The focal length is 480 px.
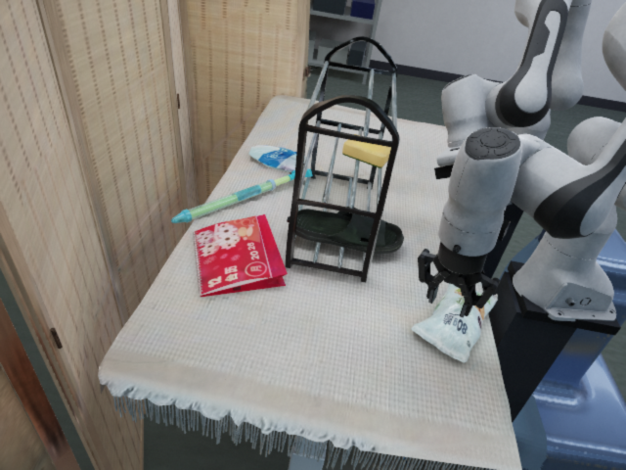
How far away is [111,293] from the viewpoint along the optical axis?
1.177 meters

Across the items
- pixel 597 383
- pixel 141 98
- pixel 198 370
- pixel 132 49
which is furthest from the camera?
pixel 597 383

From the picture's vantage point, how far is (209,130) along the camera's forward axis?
1.985m

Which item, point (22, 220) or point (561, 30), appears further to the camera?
point (561, 30)

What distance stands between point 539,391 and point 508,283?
0.504 metres

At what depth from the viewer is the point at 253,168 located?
139.7cm

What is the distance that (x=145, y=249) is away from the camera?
4.528 feet

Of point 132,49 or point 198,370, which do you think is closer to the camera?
point 198,370

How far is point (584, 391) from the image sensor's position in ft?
4.772

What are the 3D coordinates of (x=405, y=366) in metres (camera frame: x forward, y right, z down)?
(0.889, 0.172, 0.245)

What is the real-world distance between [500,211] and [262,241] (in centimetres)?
54.6

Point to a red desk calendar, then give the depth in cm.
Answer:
(243, 265), 100.2 cm

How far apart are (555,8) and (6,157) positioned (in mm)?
976

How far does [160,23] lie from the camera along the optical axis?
125.2 centimetres

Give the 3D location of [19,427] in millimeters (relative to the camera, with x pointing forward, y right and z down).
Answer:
(693, -428, 280)

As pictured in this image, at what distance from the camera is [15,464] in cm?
71.5

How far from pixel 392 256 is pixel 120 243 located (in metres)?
0.698

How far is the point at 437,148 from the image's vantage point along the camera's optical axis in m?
1.686

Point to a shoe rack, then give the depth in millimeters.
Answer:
(296, 191), 945 millimeters
